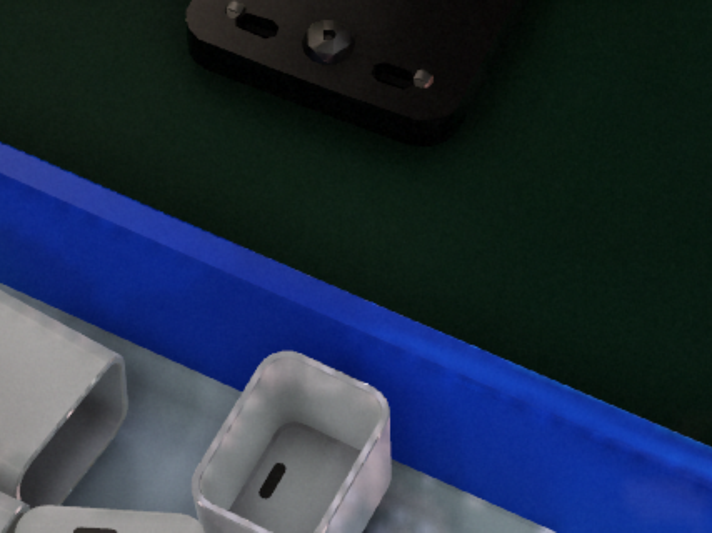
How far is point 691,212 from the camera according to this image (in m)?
0.652

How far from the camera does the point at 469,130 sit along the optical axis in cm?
66.4

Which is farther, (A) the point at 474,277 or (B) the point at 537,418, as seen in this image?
(A) the point at 474,277

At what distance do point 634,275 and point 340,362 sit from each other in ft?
0.274

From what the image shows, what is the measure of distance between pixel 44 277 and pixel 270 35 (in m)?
0.091

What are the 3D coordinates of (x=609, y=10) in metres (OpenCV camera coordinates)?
(0.061, -0.062, 0.685)

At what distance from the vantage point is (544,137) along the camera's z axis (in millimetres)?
663

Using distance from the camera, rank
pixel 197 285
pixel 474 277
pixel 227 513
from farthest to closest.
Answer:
pixel 474 277
pixel 197 285
pixel 227 513

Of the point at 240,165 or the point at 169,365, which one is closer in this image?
the point at 169,365

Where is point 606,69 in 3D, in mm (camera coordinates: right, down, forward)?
(59, -47, 675)

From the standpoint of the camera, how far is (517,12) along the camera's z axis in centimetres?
67.9

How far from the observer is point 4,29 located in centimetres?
67.7

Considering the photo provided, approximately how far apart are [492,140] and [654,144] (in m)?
0.038

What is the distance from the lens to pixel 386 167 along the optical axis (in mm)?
657

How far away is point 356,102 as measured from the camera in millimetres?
656

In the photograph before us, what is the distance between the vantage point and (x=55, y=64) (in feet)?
2.203

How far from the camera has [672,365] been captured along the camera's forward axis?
62.8 centimetres

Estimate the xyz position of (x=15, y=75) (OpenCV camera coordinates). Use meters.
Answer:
(-0.080, -0.045, 0.669)

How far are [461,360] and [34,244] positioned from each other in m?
0.099

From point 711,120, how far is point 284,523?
0.153 m

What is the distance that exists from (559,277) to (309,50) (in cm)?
8.0

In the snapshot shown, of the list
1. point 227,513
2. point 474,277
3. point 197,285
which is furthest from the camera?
point 474,277
